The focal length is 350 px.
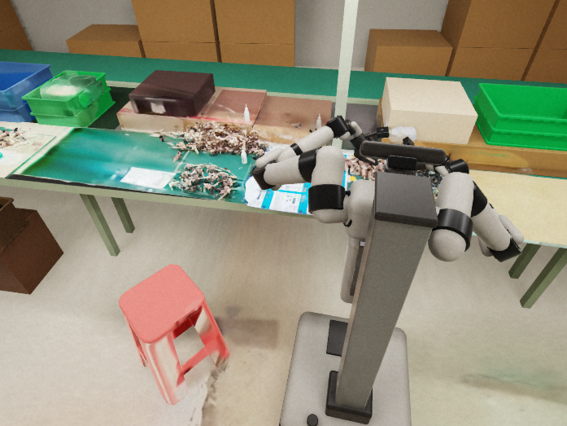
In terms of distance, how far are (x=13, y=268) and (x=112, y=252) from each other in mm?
451

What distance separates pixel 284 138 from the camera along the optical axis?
1615 mm

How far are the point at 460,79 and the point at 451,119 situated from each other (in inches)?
38.13

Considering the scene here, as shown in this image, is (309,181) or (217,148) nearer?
(309,181)

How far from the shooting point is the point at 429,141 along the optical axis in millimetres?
1481

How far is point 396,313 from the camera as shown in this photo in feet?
2.745

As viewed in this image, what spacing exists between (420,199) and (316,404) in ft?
3.412

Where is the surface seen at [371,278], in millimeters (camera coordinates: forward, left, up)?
(765, -189, -136)

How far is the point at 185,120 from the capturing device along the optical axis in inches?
64.43

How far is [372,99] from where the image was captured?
1.943m

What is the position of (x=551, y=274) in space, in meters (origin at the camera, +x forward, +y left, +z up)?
(1.639, -1.250, -0.277)

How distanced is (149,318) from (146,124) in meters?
0.900

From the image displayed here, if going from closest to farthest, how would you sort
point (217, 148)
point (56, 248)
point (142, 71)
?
point (217, 148), point (56, 248), point (142, 71)

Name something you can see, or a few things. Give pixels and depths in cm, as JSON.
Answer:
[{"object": "carton", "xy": [417, 107], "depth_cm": 141.4}]

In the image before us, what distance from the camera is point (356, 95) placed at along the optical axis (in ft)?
6.487

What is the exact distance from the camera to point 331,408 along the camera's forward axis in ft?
4.260

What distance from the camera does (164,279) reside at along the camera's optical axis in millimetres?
1455

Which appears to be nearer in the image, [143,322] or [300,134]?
[143,322]
